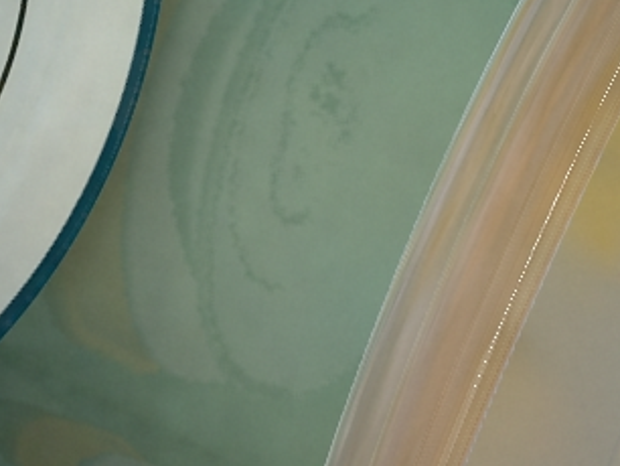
**Give the 3D distance separating the spot at (x=189, y=197) and the spot at (x=120, y=57). (Unit: centimetres)**
approx. 4.0 centimeters

**Camera-to-spot at (x=73, y=219) range? (Unit: centimetres)**
approx. 32.8 centimeters

**The spot at (x=234, y=191) is how far from the camera? (Unit: centimetres)**
approx. 34.2 centimeters

**dist the spot at (x=234, y=191) to the spot at (x=108, y=434)? (Unit: centimetres)**
approx. 6.9 centimeters

**what is distance of the spot at (x=108, y=434) to the camera
(Unit: centimetres)**
approx. 36.0 centimeters

**Between the spot at (x=185, y=337) and the spot at (x=73, y=219), what's the distance? (Unit: centimetres)**
approx. 4.1 centimeters

